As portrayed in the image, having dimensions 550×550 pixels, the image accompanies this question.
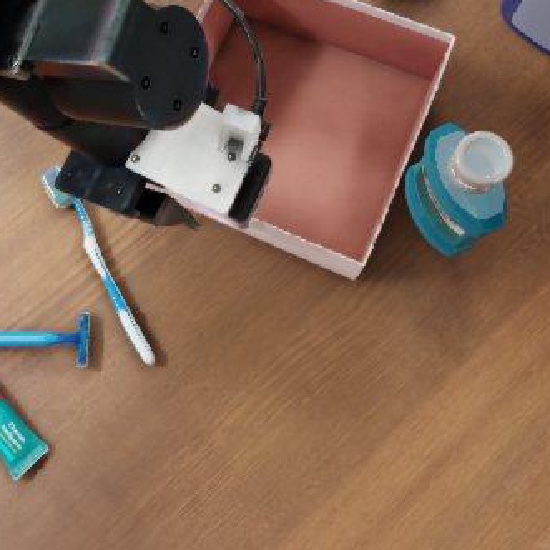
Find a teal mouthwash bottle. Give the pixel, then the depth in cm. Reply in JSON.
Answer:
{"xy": [462, 218], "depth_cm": 51.1}

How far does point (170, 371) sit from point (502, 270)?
279 millimetres

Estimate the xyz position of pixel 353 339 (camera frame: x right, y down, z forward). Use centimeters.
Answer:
(6.0, 4.8, 62.9)

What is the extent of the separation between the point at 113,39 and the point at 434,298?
0.40m

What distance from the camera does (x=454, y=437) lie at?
61.9 centimetres

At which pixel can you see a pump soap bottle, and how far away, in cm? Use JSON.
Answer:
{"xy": [545, 25], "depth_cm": 61.0}

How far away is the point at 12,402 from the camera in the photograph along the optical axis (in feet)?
2.06

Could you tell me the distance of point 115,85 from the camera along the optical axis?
0.31m

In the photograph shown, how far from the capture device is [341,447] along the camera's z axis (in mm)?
620

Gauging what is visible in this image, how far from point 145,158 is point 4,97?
0.292ft

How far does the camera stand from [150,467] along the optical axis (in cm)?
62.1

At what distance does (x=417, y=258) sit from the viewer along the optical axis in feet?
2.08

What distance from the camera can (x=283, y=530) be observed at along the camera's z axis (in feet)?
2.02

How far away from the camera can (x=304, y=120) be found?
25.45 inches

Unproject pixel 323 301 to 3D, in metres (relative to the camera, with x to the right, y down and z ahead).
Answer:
(0.037, 0.019, 0.633)
